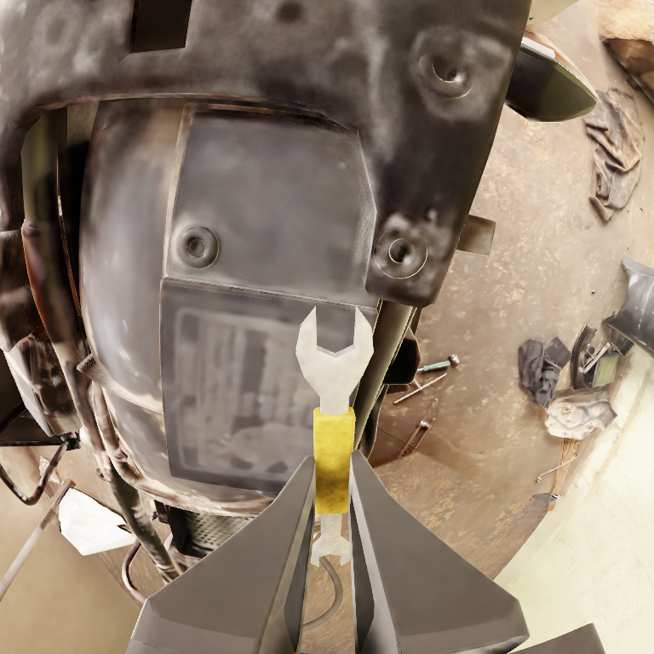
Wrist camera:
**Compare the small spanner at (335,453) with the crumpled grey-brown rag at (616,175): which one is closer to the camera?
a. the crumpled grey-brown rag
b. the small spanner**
b

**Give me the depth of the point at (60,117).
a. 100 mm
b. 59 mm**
a

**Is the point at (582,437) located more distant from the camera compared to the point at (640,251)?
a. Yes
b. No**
a

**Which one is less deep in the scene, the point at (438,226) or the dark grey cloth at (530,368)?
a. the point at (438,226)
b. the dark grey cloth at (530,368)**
a

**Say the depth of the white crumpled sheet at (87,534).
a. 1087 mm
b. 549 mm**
a

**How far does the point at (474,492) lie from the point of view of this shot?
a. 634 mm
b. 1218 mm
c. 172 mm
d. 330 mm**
b

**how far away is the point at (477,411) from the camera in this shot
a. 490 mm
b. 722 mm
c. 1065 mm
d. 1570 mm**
c

